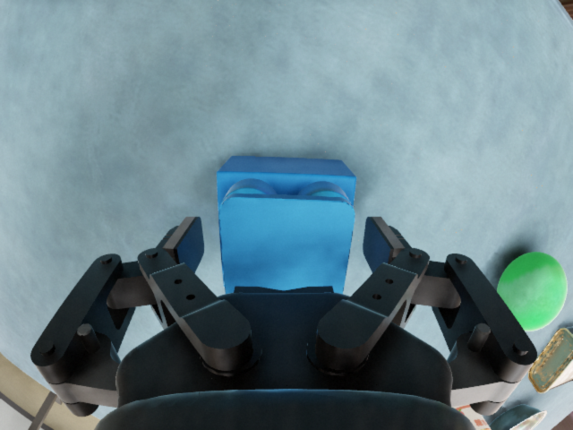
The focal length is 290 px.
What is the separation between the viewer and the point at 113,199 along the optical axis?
0.170 m

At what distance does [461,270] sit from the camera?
9.1cm

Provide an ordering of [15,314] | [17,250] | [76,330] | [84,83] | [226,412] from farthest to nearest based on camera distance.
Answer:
1. [15,314]
2. [17,250]
3. [84,83]
4. [76,330]
5. [226,412]

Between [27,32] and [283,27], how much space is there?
189 millimetres

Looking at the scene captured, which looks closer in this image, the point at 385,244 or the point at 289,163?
the point at 385,244

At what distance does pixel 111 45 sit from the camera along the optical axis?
0.434 feet

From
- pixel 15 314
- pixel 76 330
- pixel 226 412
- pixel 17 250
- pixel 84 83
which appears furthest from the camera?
pixel 15 314

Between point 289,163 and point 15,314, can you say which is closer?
point 289,163

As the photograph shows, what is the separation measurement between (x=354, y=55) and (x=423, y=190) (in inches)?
3.59

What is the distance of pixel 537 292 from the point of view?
0.479 feet

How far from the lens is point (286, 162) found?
14.8 cm

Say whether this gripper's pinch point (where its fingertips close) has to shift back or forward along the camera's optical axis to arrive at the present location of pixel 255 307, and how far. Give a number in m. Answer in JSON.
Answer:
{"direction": "back", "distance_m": 0.075}

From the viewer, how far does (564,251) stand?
0.623 ft

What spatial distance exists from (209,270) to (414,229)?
0.139 meters

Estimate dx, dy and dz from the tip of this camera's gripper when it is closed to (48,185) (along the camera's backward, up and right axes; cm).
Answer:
(-1.2, 2.9, -17.6)

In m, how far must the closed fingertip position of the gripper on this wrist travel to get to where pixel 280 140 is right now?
0.049

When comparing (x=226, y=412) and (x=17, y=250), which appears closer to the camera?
(x=226, y=412)

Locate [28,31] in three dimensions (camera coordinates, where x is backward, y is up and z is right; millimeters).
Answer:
(-120, 132, -186)

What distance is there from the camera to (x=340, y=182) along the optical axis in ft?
0.420

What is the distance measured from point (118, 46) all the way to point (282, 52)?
99 millimetres

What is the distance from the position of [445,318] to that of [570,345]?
1.089 feet

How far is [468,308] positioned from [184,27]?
18.5 centimetres

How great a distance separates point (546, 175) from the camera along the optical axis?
0.532 ft

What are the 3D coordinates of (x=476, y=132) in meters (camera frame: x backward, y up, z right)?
(-0.153, 0.053, 0.121)

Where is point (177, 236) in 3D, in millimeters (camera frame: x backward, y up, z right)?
(-119, -9, -47)

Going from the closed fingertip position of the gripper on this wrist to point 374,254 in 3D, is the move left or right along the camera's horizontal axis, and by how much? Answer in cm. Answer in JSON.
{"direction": "right", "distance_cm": 4.3}

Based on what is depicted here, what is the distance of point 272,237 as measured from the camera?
115 mm
